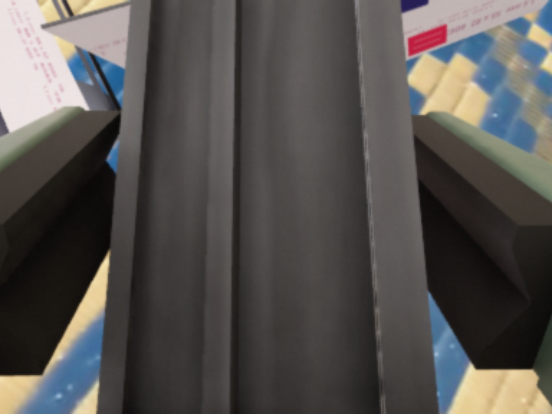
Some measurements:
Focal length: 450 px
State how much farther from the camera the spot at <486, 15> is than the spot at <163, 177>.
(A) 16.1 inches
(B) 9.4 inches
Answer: B
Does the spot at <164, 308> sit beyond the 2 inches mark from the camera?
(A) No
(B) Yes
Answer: B
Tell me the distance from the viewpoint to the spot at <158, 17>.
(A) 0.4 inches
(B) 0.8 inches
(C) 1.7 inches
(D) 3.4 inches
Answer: D
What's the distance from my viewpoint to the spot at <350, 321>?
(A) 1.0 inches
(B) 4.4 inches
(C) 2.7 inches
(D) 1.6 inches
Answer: C
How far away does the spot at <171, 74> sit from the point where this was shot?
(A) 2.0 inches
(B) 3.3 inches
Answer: B
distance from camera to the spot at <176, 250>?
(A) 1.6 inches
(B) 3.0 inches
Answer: B
